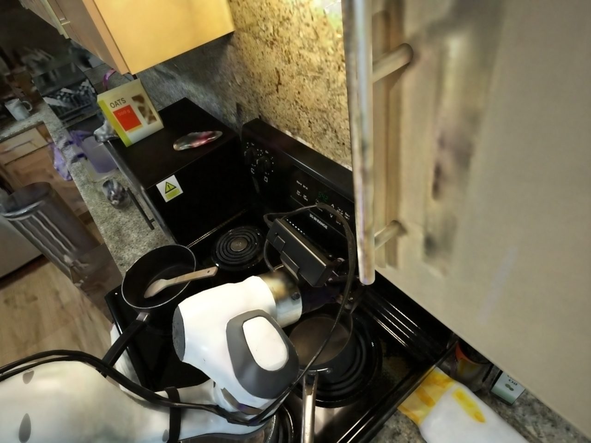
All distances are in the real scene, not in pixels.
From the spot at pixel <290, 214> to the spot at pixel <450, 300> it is 16.9 inches.
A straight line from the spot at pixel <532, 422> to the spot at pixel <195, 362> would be 27.5 inches long.
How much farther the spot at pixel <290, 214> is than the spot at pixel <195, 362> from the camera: 9.0 inches.
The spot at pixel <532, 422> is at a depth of 28.1 inches.
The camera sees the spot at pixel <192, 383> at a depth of 33.1 inches.
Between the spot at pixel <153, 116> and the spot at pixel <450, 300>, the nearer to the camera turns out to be the spot at pixel <450, 300>.
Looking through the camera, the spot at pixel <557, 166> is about 5.7 inches away.
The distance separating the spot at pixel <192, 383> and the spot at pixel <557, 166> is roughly 34.5 inches.
